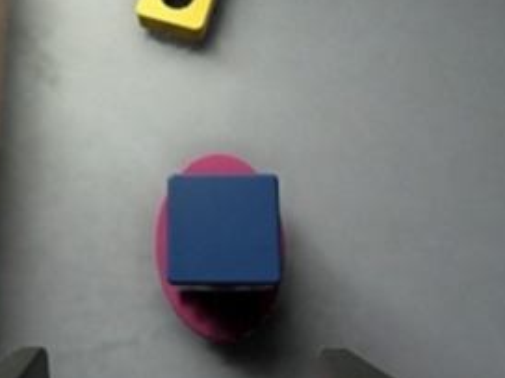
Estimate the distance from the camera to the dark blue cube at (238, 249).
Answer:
approx. 128 mm
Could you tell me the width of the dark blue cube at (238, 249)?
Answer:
approx. 29 mm
